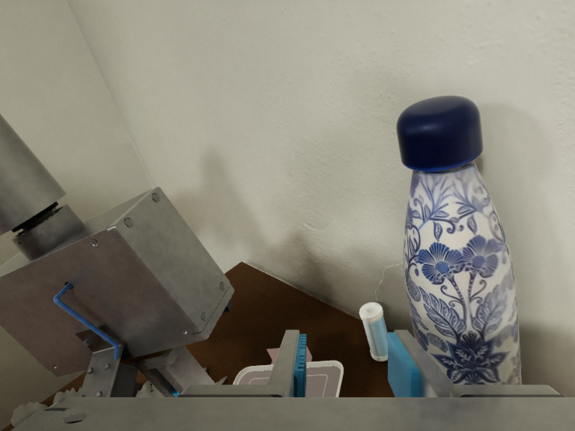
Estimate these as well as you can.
From the viewpoint of this photo, the point at (x=521, y=309) is 32.1 centimetres away.
From the viewpoint of this photo, the point at (x=37, y=429) is 8.6 centimetres away.
From the viewpoint of this photo, the point at (x=334, y=117) is 37.4 centimetres away.
From the viewpoint of this photo, the pale blue thread spool at (x=380, y=346) is 42.7 centimetres away.
From the viewpoint of this photo, the point at (x=512, y=388) is 10.5 centimetres away.
From the viewpoint of this photo, the point at (x=557, y=210) is 26.1 centimetres away.
